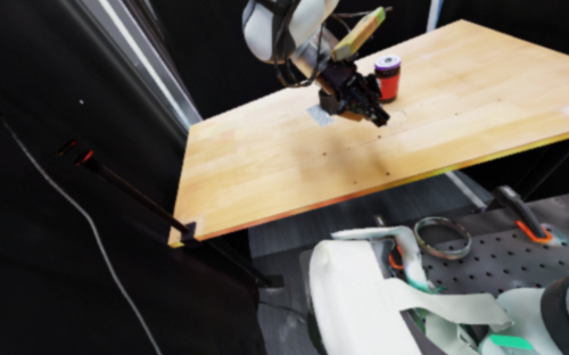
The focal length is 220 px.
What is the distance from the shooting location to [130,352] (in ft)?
1.393

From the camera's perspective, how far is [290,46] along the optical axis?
1.068ft

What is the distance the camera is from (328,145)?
2.296 ft

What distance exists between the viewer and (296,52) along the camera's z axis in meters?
0.425

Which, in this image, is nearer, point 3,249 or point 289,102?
point 3,249

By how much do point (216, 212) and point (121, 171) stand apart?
0.301m

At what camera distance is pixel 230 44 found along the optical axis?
978 mm

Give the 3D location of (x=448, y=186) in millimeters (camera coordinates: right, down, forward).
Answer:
(928, 31, 1449)

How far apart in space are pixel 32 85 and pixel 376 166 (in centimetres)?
82.7

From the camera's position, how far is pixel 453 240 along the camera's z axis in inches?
19.14

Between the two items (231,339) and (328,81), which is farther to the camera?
(231,339)

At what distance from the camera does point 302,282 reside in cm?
131.2

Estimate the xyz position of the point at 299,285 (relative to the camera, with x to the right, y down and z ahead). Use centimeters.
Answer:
(5.7, 58.9, 130.8)

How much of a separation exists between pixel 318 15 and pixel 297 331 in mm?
1331

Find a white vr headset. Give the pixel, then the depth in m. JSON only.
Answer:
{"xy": [349, 272], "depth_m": 0.293}

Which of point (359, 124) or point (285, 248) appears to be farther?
point (285, 248)

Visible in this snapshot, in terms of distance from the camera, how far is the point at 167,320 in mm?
574

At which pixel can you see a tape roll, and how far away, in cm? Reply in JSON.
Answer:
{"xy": [458, 253], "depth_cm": 44.7}

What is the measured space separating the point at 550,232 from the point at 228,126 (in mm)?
887
